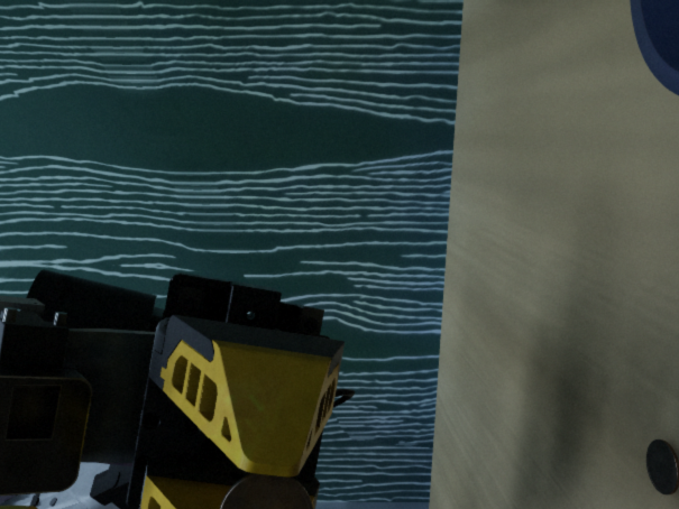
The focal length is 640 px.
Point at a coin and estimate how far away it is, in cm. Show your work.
Pixel: (666, 457)
Endpoints: (663, 440), (663, 494)
Size in the image = 494 - 440 = 54 px
Real size: about 2.4 cm
Distance = focal length * real size / size in the image = 640 * 2.4 / 54 = 28.4 cm
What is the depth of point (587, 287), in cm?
36.8
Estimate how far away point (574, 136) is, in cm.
38.8
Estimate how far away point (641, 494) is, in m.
0.310
